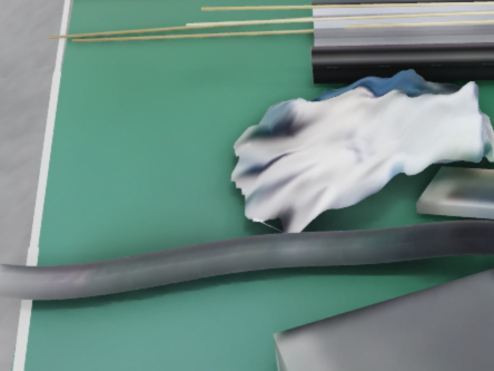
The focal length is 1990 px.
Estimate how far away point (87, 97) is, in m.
1.704
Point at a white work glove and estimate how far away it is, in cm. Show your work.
Position in the image: (305, 169)
Edge pixels: (240, 188), (486, 126)
Span in the image = √((486 − 240)² + (188 − 126)²) = 254 px
Physical span ≈ 20.1 cm
Distance = focal length × physical span / span in the image = 1990 × 20.1 / 254 = 157.5 cm
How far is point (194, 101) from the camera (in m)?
1.686
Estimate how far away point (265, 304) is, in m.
1.541
